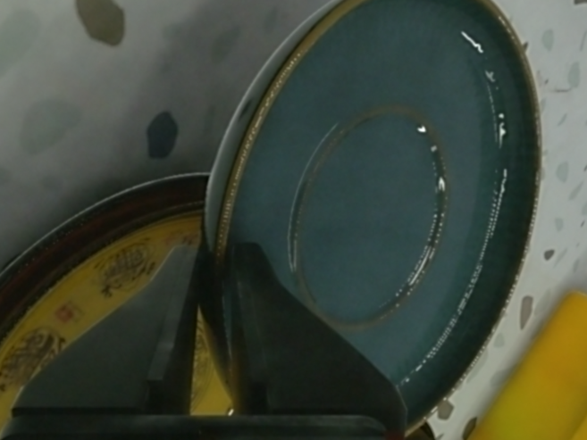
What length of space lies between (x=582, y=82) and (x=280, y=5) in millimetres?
214

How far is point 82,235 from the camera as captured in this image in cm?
23.3

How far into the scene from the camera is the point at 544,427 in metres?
0.49

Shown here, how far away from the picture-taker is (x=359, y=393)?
13.7 cm

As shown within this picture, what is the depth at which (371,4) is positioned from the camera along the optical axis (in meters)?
0.22

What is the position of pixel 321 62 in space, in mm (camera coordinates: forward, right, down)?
(215, 7, -41)

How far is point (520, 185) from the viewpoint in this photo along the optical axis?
0.29m

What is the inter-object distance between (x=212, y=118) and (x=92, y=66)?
0.05 meters

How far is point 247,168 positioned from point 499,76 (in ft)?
0.34

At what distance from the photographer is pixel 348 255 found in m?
0.24

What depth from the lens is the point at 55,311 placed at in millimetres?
240

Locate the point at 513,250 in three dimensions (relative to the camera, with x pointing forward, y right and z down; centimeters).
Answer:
(29.0, 7.4, 1.0)

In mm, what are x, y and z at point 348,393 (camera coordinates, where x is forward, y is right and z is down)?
(137, 9, 28)

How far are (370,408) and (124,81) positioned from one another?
14.1 cm

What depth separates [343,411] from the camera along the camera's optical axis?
0.436 feet

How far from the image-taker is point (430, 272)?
0.27 m
